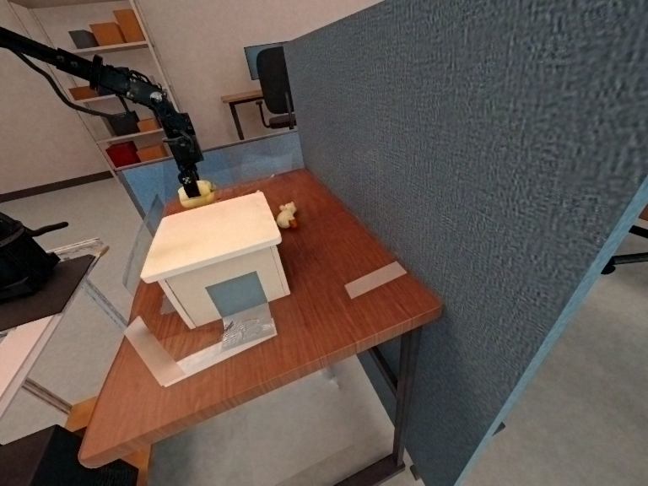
- What distance separates the cream drawer box at pixel <231, 236> from the camera? In m, please. Number only.
= 0.310
- What distance separates the pale yellow plush toy at pixel <282, 220> from the camera? In m, please. Number only.
= 0.494
- What distance separates pixel <318, 169> from the camera? In m, please. Number only.
= 0.657
